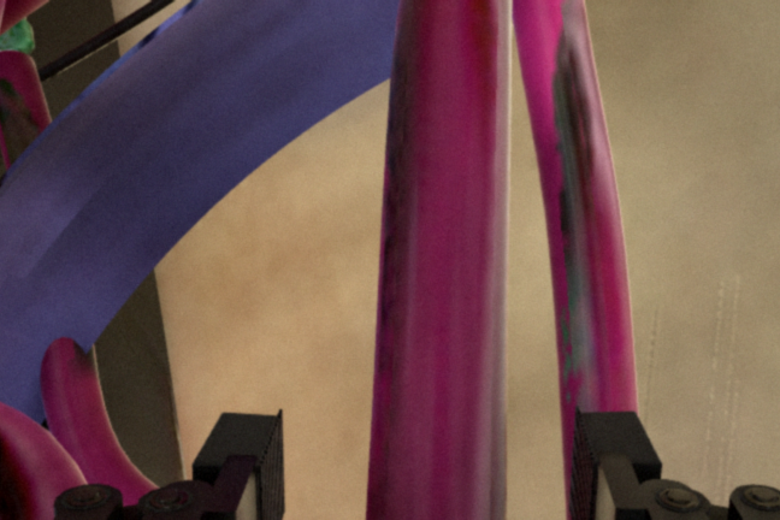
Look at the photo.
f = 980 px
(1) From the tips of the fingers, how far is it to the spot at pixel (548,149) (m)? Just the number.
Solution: 0.111
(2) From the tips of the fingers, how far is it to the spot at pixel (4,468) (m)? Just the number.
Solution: 0.075
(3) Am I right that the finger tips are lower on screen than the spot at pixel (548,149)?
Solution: yes
